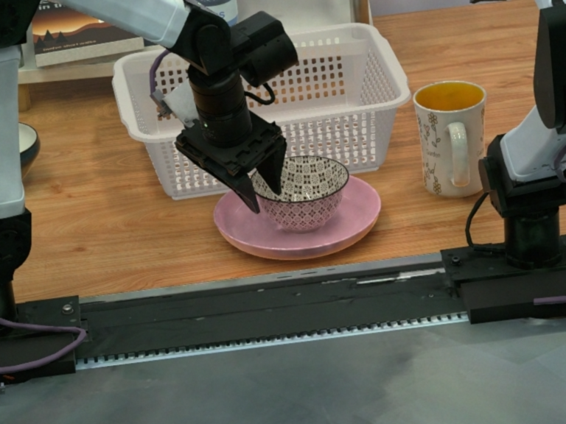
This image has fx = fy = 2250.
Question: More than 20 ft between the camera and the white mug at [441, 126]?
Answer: No

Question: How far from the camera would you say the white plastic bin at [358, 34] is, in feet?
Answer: 10 ft

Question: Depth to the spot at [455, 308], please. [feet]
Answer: 8 ft

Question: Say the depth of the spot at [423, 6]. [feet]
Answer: 11 ft

